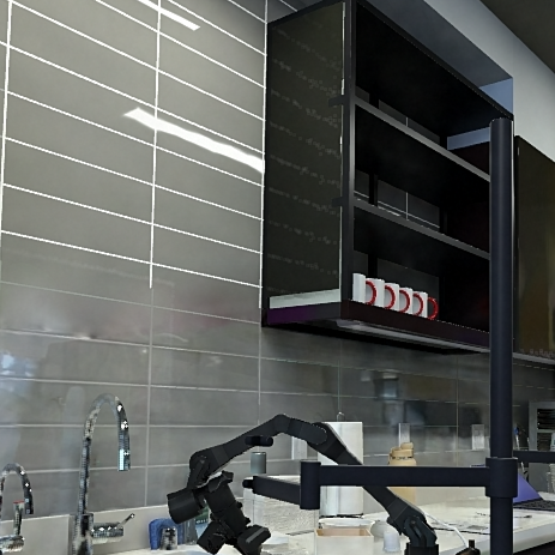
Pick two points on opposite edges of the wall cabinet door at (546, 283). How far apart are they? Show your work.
Physical size ≈ 85.5 cm
Edge pixels: (546, 156), (546, 357)
Apparent size = 357 − 156 = 201 px
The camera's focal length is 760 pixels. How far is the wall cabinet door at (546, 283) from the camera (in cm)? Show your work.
Depth = focal length × physical size ÷ apparent size = 760 × 85.5 ÷ 201 = 323.3 cm
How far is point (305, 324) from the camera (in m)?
2.396
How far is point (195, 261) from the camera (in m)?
2.080
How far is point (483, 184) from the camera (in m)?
2.832
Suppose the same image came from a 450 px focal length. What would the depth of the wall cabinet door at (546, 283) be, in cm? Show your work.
Depth = focal length × physical size ÷ apparent size = 450 × 85.5 ÷ 201 = 191.4 cm
